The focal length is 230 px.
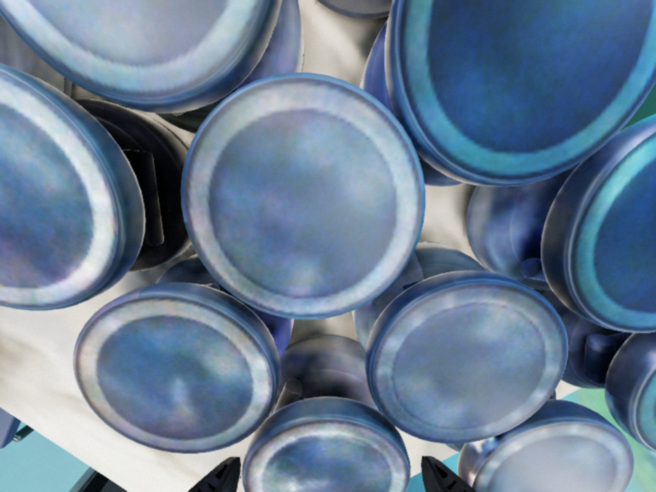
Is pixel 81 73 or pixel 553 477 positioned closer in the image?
pixel 81 73

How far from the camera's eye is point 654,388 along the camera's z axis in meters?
0.07

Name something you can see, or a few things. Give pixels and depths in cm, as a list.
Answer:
- blue-grey disc (318, 166): 5.4 cm

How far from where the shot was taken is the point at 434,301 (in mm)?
64

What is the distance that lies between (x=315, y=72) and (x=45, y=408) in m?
0.22

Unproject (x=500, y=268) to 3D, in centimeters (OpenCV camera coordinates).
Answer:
(6.9, 0.9, 9.2)

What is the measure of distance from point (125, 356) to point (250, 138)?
72 millimetres

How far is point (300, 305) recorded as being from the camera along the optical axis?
0.06 m

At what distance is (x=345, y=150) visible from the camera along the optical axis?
53 millimetres

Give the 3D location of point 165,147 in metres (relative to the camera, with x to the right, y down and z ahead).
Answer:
(-0.056, -0.034, 0.079)

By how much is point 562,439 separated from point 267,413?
0.330ft

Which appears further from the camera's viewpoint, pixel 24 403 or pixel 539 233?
pixel 24 403

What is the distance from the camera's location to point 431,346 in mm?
68

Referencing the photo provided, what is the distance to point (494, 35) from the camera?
0.05 metres

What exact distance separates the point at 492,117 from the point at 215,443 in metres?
0.12

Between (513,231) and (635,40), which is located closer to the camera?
(635,40)

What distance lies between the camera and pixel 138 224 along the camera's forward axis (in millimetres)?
62

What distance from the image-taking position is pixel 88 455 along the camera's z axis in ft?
0.45
